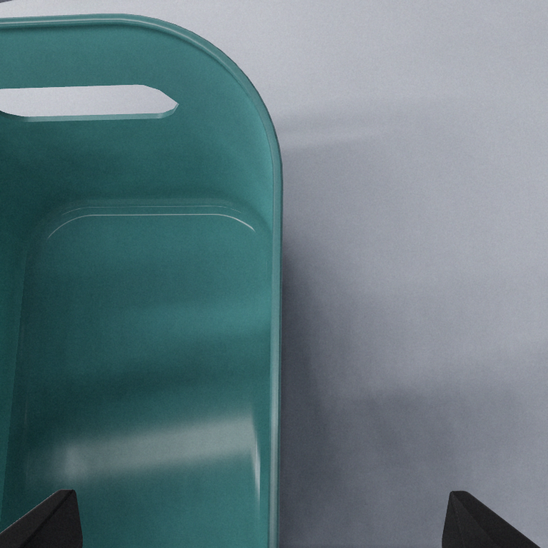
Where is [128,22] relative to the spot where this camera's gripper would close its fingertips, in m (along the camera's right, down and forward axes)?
(-0.043, -0.124, 0.068)

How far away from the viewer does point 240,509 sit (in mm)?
282

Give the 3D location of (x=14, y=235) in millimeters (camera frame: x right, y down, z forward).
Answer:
(-140, -21, 303)

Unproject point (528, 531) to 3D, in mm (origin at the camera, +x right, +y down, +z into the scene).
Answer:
(124, 125, 272)

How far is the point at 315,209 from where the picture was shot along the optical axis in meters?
0.311

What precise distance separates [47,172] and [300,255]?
137mm

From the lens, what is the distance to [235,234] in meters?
0.310

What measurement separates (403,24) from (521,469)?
0.252 metres

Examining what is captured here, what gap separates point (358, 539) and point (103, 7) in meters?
0.338

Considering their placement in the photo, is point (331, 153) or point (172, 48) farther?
point (331, 153)

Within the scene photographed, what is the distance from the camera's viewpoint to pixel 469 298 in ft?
0.967

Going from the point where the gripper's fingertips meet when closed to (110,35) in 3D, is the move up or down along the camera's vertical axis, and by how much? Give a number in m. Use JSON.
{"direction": "up", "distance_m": 0.123}

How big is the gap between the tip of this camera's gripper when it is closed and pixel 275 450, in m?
0.040

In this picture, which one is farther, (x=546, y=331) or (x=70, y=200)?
(x=70, y=200)

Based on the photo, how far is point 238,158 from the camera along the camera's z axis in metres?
0.243

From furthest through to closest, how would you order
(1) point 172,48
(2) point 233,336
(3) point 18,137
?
(2) point 233,336 → (3) point 18,137 → (1) point 172,48

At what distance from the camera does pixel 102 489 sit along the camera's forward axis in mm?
290

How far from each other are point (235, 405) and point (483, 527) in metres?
0.213

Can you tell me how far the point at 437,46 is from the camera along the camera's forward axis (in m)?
0.323

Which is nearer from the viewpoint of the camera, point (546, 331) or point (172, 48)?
point (172, 48)

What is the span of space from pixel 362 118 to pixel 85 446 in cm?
23.5

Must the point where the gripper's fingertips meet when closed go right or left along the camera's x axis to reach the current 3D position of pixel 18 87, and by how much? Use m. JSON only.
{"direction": "left", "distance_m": 0.094}

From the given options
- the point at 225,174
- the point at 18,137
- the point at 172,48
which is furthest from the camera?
the point at 225,174

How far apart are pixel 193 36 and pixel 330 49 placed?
178 millimetres

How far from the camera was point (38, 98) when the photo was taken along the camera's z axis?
0.338 m

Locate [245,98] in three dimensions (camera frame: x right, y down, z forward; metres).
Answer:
(-0.009, -0.055, 0.174)

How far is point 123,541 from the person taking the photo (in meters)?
0.284
